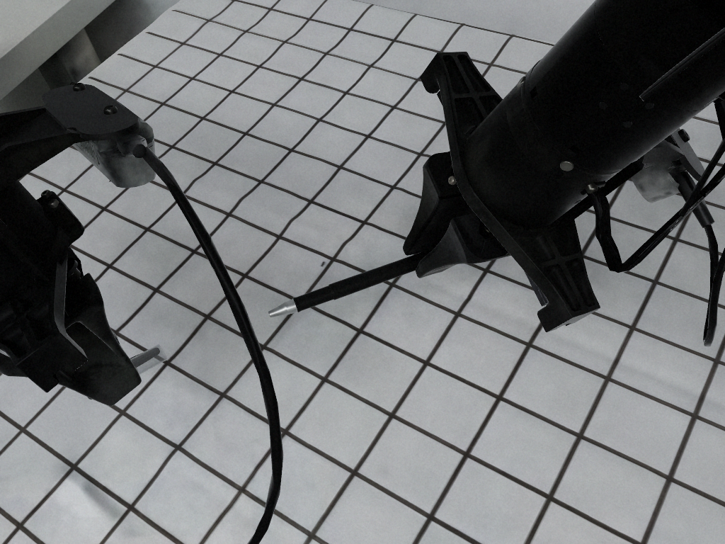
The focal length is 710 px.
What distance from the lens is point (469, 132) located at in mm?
332

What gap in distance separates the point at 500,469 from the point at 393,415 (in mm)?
66

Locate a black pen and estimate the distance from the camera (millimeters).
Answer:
(383,274), 396 millimeters

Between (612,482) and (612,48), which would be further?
(612,482)

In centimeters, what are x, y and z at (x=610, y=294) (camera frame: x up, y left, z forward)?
(-1.4, -15.1, 42.9)

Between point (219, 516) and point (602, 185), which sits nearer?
point (602, 185)

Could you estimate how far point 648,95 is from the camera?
0.136 m

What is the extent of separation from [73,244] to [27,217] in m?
0.236

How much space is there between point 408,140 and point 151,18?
484mm

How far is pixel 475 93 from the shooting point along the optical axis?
0.346m

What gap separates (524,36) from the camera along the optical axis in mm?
598

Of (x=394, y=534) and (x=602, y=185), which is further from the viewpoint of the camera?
(x=394, y=534)

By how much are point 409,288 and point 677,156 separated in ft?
0.593

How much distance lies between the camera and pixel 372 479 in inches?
14.79

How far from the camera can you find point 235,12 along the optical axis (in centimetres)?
68.9

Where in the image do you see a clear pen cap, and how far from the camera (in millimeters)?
(158, 353), 377 millimeters

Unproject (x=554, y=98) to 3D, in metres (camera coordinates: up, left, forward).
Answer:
(0.066, -0.073, 0.268)

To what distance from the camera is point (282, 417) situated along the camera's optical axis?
0.406 meters

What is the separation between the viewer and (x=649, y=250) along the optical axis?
0.274 m
